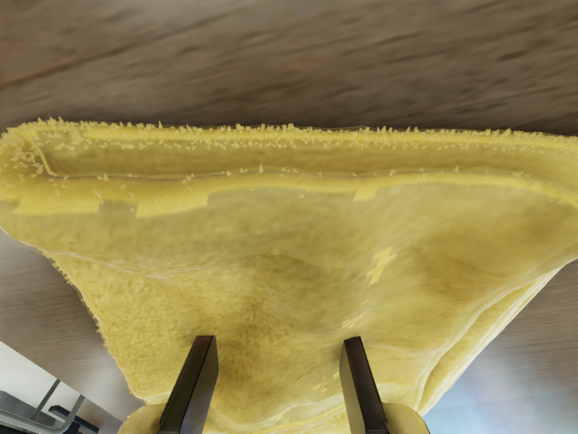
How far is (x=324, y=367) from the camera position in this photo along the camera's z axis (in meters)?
0.12

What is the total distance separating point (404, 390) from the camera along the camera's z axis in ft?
0.46

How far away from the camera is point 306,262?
74 millimetres

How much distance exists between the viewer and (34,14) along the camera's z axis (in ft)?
0.20

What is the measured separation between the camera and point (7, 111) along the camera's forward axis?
0.07 m

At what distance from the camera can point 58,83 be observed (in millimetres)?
69

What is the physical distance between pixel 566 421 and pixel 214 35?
0.32 metres

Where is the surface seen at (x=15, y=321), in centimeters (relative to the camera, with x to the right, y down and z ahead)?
(-12.7, 4.8, 12.4)

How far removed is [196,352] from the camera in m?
0.10

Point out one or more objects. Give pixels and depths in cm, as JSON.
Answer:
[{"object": "chair", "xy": [18, 423], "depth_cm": 86.3}]

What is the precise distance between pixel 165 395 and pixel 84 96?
0.14 metres

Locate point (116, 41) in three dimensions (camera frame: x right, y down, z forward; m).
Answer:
(-0.042, -0.042, 0.064)

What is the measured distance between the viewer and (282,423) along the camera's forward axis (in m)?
0.14

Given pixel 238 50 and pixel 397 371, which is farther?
pixel 397 371

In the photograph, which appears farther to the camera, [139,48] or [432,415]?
[432,415]

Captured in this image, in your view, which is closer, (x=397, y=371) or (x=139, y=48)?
(x=139, y=48)

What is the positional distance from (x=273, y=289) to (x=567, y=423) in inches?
10.39
